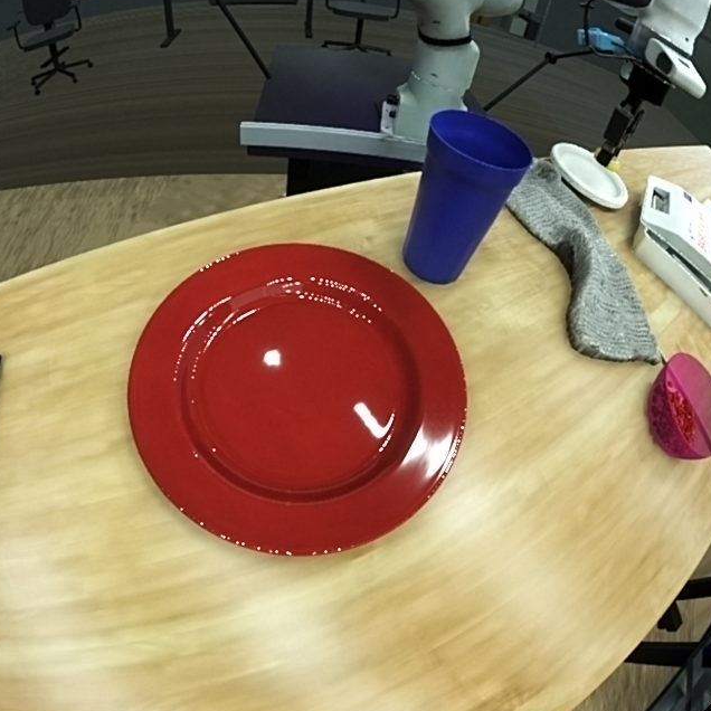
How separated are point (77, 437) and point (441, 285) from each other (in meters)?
0.353

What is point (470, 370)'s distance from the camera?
34.0 centimetres

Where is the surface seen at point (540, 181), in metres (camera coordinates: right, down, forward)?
(0.278, -0.240, 0.495)

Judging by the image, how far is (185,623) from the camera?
209mm

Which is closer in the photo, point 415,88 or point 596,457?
point 596,457

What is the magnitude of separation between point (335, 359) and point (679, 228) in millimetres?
540

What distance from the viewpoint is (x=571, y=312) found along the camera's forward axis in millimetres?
376

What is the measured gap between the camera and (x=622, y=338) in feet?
1.232

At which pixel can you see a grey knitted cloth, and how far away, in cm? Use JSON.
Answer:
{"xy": [559, 219], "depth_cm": 44.7}

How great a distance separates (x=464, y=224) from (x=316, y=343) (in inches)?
6.13

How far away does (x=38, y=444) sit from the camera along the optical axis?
0.781 feet

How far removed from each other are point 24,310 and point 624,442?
1.990 ft

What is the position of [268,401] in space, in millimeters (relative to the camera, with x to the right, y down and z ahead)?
(-64, 36, 291)

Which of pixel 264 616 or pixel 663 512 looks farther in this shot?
pixel 663 512

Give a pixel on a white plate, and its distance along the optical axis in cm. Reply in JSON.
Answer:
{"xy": [600, 191], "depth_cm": 52.8}

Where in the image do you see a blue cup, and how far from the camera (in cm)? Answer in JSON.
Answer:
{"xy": [452, 176], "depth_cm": 26.8}

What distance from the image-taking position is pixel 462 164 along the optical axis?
253 millimetres

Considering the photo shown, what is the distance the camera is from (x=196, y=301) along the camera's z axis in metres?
0.304

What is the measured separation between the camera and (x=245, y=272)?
32.6 centimetres

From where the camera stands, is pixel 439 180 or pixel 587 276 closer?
pixel 439 180

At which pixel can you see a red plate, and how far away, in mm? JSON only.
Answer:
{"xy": [352, 419], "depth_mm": 297}
